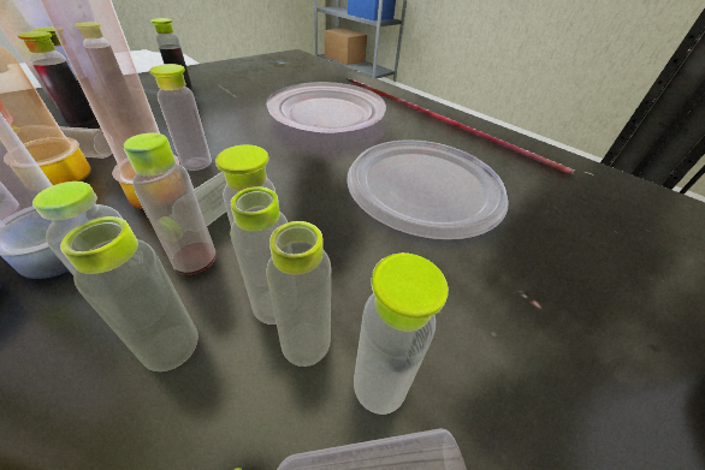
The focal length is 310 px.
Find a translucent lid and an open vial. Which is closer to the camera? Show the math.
Translucent lid: at (383, 179), depth ≈ 19.8 cm
Open vial: at (146, 293), depth ≈ 8.2 cm
Depths: 8.2 < 19.8
Closer to the camera: open vial
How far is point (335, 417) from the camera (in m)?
0.097
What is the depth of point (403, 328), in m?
0.066
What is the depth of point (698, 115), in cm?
60.5
